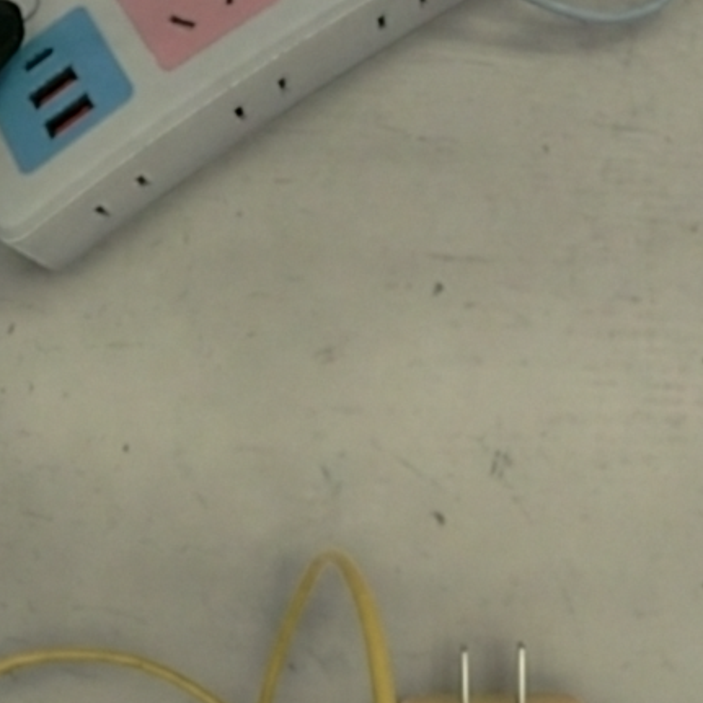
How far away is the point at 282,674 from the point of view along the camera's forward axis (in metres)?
0.191

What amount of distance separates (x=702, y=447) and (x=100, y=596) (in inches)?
6.20

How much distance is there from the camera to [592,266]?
0.640ft

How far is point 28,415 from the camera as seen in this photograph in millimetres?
207

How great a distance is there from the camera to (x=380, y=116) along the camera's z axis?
0.207 m

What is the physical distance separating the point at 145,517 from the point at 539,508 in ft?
0.321

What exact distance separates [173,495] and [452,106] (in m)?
0.123

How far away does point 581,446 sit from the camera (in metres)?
0.190

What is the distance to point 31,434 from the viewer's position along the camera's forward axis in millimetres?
206

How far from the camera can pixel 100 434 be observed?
20.4 centimetres

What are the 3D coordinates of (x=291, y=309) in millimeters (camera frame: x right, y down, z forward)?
(-15, -11, 202)

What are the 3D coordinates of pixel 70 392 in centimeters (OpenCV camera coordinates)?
(-7.4, 1.1, 20.6)

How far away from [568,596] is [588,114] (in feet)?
0.405

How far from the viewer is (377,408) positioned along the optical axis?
19.7cm

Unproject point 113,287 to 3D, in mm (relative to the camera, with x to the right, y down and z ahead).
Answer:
(-63, -16, 209)

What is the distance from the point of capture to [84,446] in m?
0.204

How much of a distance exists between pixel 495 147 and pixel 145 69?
0.295 feet
